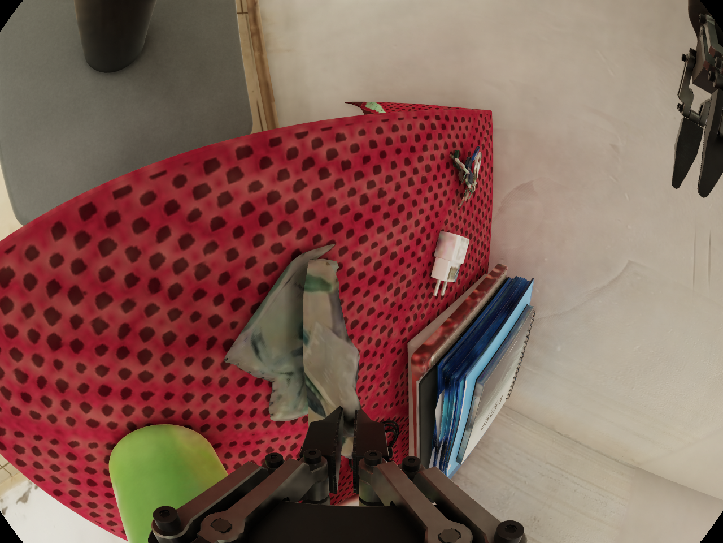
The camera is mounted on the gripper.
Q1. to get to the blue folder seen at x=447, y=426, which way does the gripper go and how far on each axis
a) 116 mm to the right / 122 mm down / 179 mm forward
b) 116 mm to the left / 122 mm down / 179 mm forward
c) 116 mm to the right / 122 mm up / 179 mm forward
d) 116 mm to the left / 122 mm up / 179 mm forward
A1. a

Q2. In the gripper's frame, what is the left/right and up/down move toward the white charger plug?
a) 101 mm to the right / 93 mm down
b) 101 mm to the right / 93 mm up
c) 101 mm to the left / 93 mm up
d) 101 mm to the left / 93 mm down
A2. b

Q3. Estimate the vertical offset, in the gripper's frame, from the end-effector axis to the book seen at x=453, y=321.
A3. 18 mm up.

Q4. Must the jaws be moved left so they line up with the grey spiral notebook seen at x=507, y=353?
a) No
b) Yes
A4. a

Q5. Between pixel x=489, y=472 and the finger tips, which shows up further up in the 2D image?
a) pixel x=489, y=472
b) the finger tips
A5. b

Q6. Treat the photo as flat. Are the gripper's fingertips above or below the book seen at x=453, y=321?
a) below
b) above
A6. a

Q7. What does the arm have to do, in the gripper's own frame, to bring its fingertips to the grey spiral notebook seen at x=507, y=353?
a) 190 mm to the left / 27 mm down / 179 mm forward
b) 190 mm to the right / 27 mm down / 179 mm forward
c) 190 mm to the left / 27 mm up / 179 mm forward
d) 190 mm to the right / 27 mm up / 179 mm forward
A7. b

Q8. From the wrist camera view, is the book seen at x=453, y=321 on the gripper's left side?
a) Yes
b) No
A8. b

